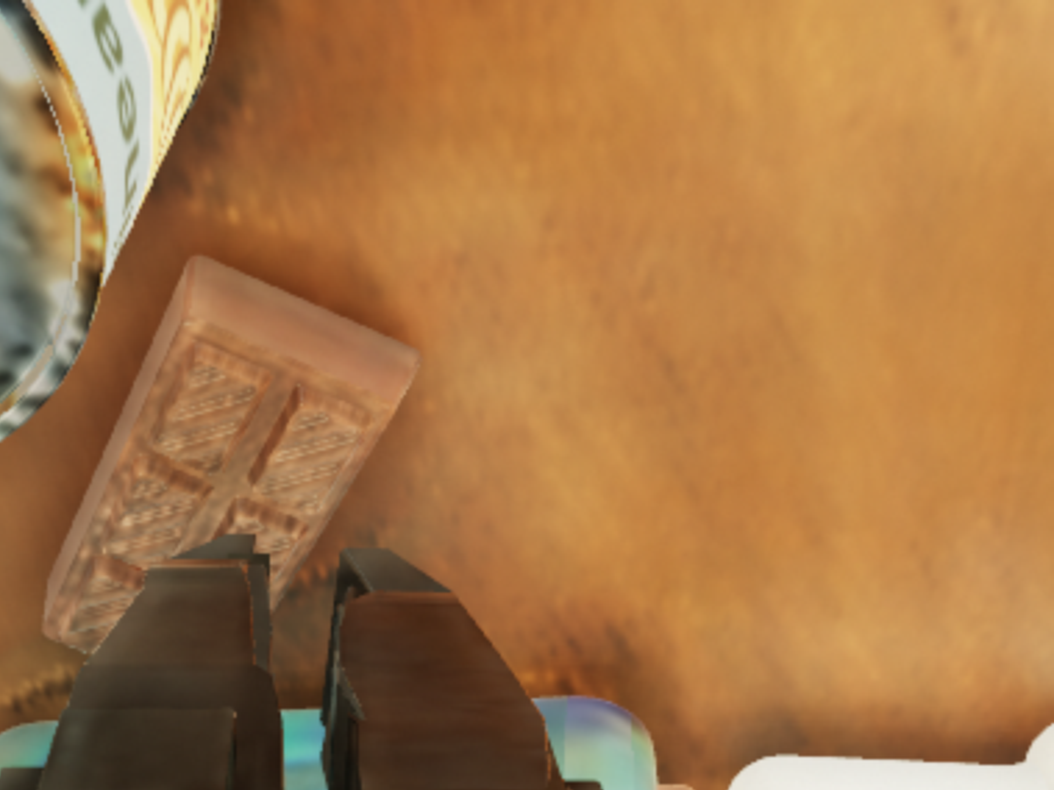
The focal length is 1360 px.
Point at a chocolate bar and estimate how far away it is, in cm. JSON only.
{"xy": [237, 354], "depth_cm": 16.2}
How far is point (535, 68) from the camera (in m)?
0.149
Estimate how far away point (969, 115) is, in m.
0.147
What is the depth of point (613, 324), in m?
0.168
